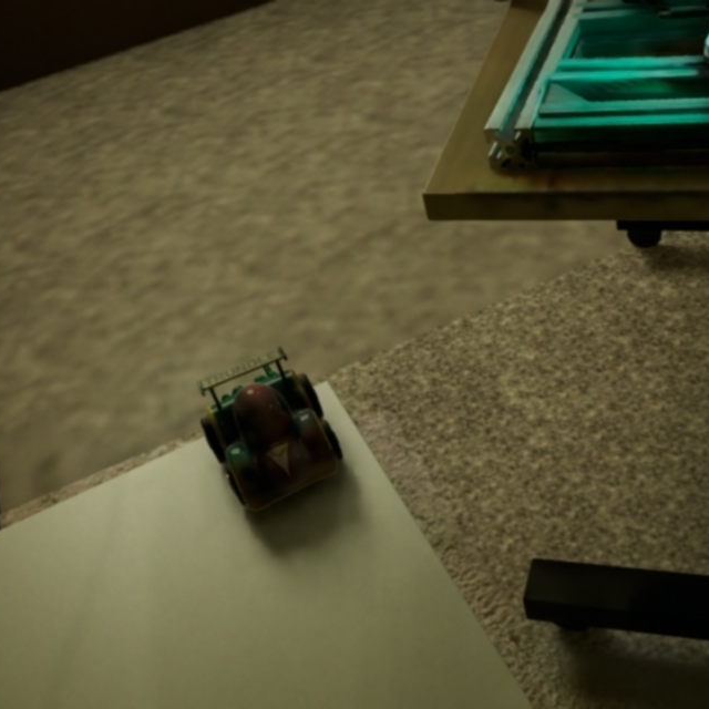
- Does the width of the toy car near x=267, y=414 exceed 4 inches?
- no
- i need the depth for the toy car near x=267, y=414
(in inches)
- roughly 20.1 inches
